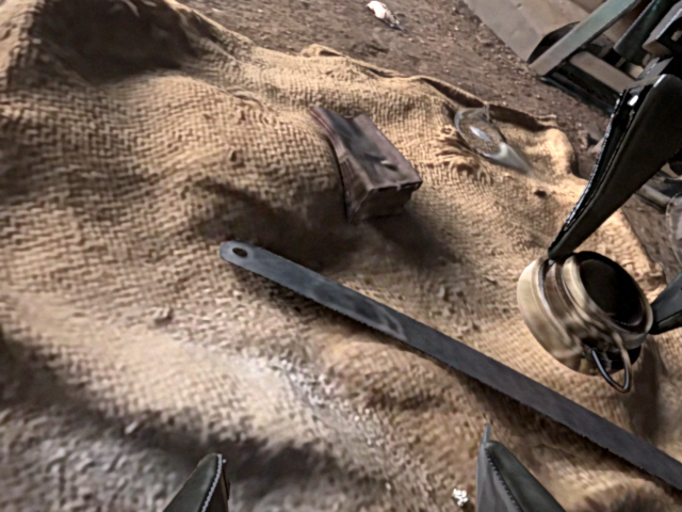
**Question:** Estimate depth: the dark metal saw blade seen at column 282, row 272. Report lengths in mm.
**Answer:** 262 mm

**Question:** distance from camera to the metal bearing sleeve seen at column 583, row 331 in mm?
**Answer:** 176 mm

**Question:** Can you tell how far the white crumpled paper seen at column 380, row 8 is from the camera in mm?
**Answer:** 613 mm

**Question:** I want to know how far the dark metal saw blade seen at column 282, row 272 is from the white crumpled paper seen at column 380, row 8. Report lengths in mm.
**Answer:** 497 mm

